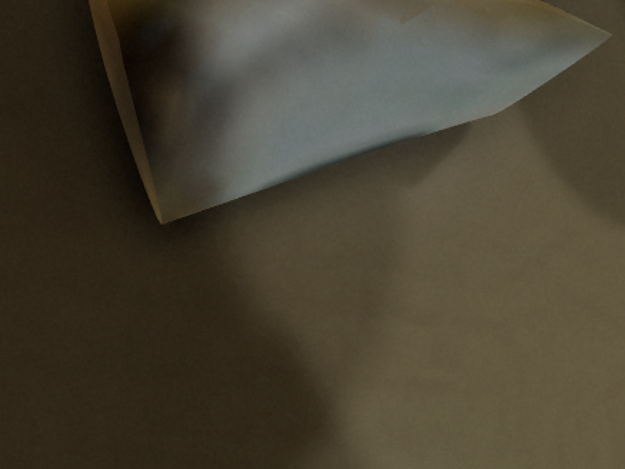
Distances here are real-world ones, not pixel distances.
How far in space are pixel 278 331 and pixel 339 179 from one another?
0.119 feet

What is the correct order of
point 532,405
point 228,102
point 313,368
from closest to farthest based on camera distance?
point 228,102 < point 313,368 < point 532,405

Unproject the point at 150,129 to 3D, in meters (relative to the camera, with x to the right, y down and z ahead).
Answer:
(-0.026, -0.017, 0.101)

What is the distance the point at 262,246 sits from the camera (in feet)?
0.421

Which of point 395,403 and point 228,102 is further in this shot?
point 395,403

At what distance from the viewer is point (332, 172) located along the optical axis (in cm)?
13.8

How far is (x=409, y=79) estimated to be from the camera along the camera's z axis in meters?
0.119

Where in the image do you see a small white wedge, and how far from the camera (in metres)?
(253, 30), 0.101 metres

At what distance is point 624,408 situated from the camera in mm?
161

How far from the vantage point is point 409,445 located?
0.441 feet

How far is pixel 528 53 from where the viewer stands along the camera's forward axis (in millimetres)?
122

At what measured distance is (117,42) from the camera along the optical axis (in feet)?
0.312

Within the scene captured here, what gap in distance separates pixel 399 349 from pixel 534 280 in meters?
0.044

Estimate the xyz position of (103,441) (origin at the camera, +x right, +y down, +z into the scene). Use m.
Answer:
(-0.036, 0.036, 0.111)

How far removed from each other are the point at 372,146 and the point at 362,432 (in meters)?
0.061

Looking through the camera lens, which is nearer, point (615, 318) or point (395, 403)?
point (395, 403)

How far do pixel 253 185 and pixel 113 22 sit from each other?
1.52 inches

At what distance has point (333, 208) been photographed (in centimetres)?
13.6
